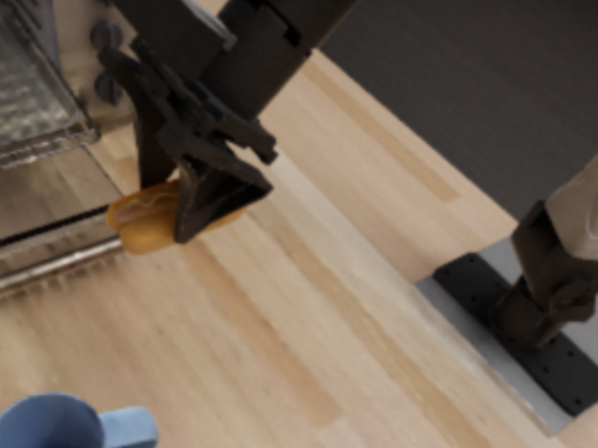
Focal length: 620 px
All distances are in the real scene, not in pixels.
- the spot at pixel x=537, y=191 / the spot at pixel x=120, y=60 distance: 204.5 cm
- closer to camera (the spot at pixel x=594, y=244 vs the spot at pixel x=97, y=437): the spot at pixel x=97, y=437
- camera-to-spot at pixel x=537, y=191 distance: 220.6 cm
- depth of the spot at pixel x=281, y=53: 36.2 cm
- distance between the spot at pixel x=594, y=244 and the spot at pixel x=148, y=168: 35.6 cm
- the spot at pixel x=281, y=53 to the spot at pixel x=97, y=437 straight line: 29.4 cm
- depth order the spot at pixel x=148, y=168 vs the spot at pixel x=120, y=60 - farther: the spot at pixel x=148, y=168
- distance from camera to the spot at pixel x=596, y=274: 54.9 cm
